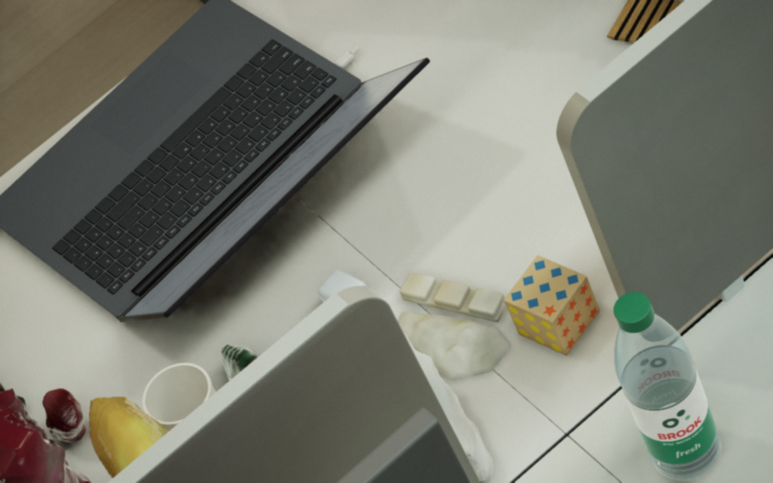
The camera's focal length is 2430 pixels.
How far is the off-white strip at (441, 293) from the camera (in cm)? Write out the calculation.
Physical span ≈ 10.5 cm
Edge pixels: (402, 284), (505, 308)
Span in pixels = sqrt((505 - 402)^2 + (308 - 284)^2) = 106 px
Distance = focal length * physical span / span in pixels = 2430 * 10.5 / 106 = 240.7 cm
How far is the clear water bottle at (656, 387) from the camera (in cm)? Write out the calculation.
Physical span ≈ 6.2 cm
Edge pixels: (626, 399), (697, 372)
Span in pixels = sqrt((697 - 626)^2 + (399 - 372)^2) = 76 px
Distance = focal length * physical span / span in pixels = 2430 * 6.2 / 76 = 198.2 cm
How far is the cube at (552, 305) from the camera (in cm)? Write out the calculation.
Physical span ≈ 7.7 cm
Edge pixels: (518, 280), (585, 329)
Span in pixels = sqrt((585 - 518)^2 + (329 - 280)^2) = 83 px
Distance = focal length * physical span / span in pixels = 2430 * 7.7 / 83 = 225.4 cm
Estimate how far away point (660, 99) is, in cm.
197.5
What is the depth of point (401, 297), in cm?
230.8
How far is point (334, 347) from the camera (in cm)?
188.9
